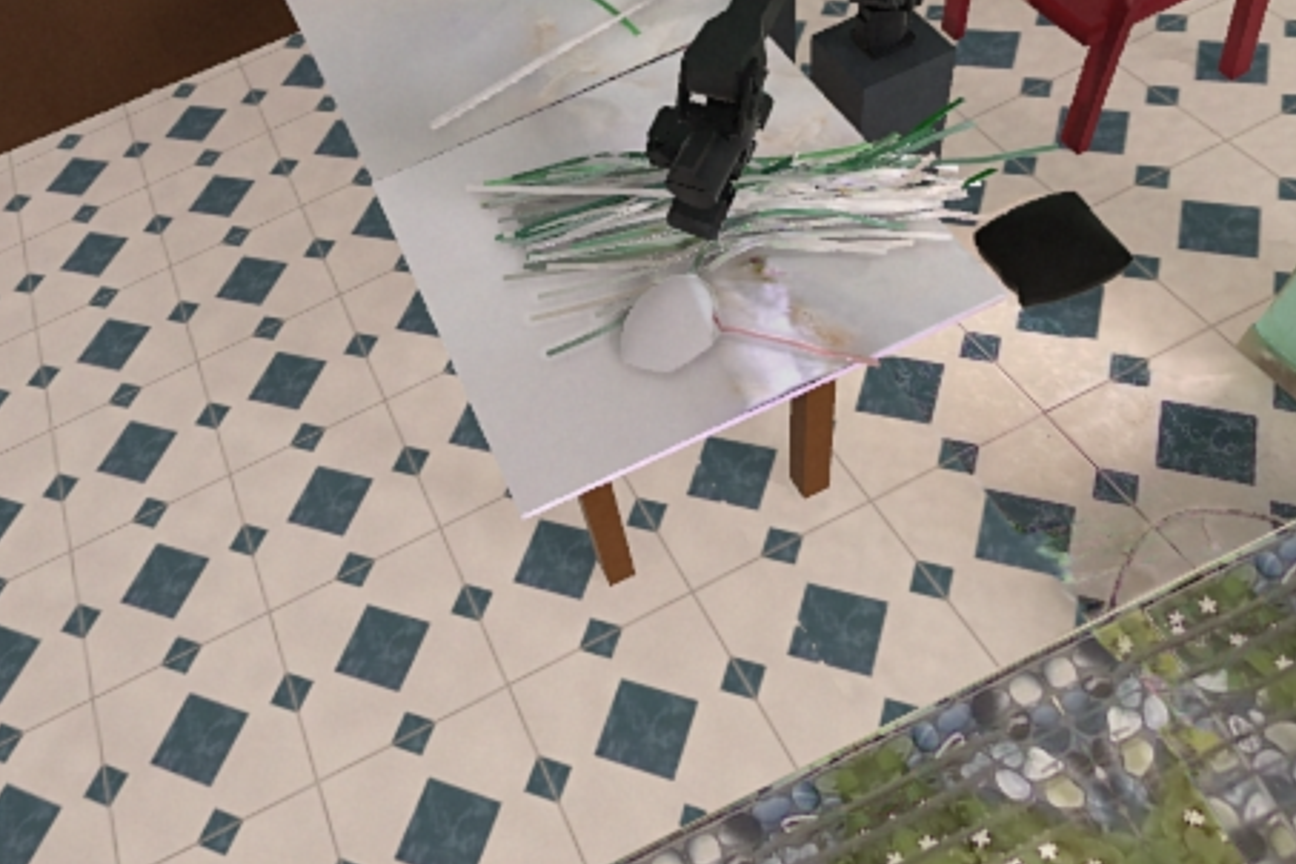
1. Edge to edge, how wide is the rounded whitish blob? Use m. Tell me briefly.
That'd be about 0.13 meters.
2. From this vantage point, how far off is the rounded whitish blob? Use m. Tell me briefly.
It's roughly 1.24 meters from the lens.
